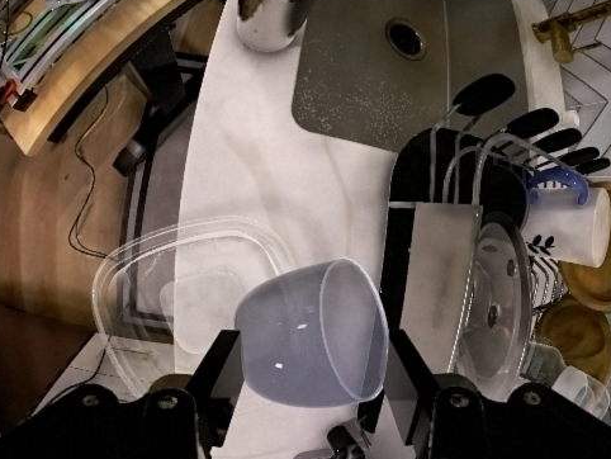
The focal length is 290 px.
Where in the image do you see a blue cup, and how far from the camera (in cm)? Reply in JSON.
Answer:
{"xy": [341, 332], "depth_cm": 8.6}

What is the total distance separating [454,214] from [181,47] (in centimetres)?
128.6

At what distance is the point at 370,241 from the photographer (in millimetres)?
277

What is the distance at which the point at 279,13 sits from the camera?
161 mm

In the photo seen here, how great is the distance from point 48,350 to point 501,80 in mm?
1274

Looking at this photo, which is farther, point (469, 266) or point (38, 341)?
point (38, 341)

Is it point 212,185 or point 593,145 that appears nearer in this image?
point 212,185

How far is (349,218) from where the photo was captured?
0.879 ft

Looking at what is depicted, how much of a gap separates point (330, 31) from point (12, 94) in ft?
1.97

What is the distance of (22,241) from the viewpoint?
859 mm

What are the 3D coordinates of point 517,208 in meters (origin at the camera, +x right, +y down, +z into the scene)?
(0.197, -0.019, 0.216)

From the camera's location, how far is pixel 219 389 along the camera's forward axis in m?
0.07

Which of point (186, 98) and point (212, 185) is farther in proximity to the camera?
point (186, 98)

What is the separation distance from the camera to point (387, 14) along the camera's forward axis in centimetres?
51.1

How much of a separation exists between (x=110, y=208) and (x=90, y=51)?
32.35 inches

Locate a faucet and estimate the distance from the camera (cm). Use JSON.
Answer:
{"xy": [550, 31], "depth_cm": 30.5}

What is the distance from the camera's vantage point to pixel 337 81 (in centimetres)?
49.2

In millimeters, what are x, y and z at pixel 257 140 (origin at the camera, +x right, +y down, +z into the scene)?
(-41, -77, 237)

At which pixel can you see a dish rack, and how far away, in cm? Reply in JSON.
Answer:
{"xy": [425, 280], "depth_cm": 19.2}

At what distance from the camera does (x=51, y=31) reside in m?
0.28

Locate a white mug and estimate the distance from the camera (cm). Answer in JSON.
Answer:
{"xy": [579, 225], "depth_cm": 18.6}
